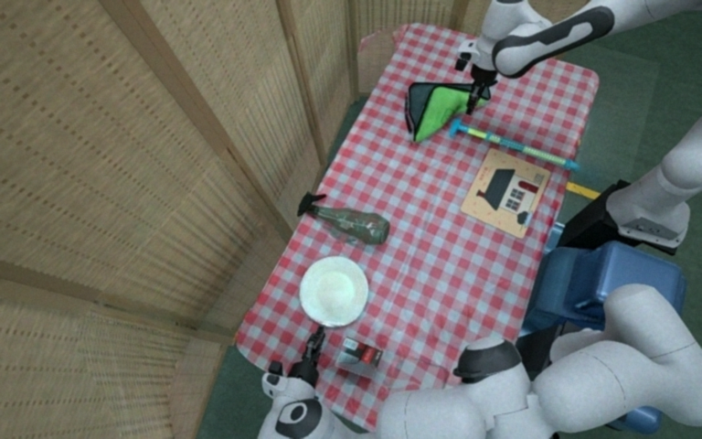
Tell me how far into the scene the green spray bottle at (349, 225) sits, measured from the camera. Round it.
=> 45 inches
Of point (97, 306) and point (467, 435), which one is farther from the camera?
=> Point (97, 306)
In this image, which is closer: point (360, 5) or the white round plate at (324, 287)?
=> The white round plate at (324, 287)
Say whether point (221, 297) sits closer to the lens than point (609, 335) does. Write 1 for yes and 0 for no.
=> 0
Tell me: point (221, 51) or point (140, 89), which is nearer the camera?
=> Point (140, 89)
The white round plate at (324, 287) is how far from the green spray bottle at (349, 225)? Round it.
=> 8 inches
